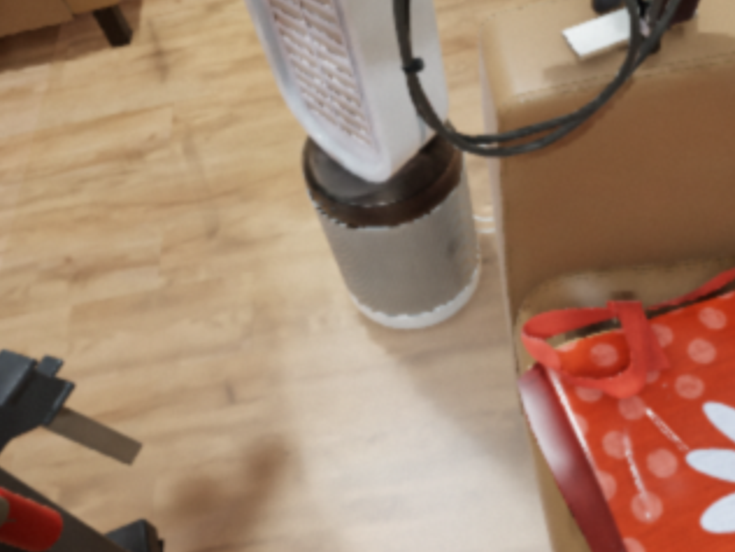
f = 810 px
Input: Given the surface at (326, 199) and the surface at (410, 299), return the one closer to the camera.
A: the surface at (326, 199) B: the surface at (410, 299)
Output: A: the surface at (326, 199)
Input: From the camera's point of view, is the surface at (598, 490) or the surface at (410, 294) farther away?
A: the surface at (598, 490) B: the surface at (410, 294)
Output: B: the surface at (410, 294)
Input: From the camera's point of view, is the surface at (678, 15) more than 30 centimetres away?
A: Yes B: No
Output: A: Yes
Input: I need to know which of the surface at (445, 203) and the surface at (401, 10) is farther from the camera.
A: the surface at (445, 203) B: the surface at (401, 10)
Output: A: the surface at (445, 203)
Input: Could you tell me how far apart the surface at (410, 294) and the surface at (410, 299) really are? In cm, please.
Output: 1.3 centimetres
